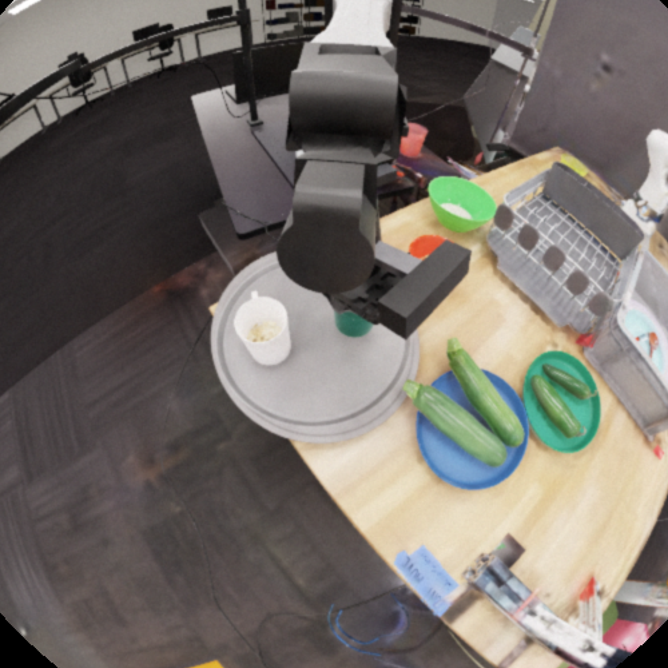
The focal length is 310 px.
Range to the white mug at column 282, row 342 in millimeters? Leave out the unit.
421
Give me the range from the camera to the surface at column 306, row 75. Use millimeters. Leave out the unit.
141
From where the camera is, is the large green zucchini at column 456, row 356 the more distant one compared to the cutlery caddy at column 600, row 206?
No
Who's farther from the camera here, the bright green bowl at column 465, row 189 or the grey dish rack at column 560, row 263?
bright green bowl
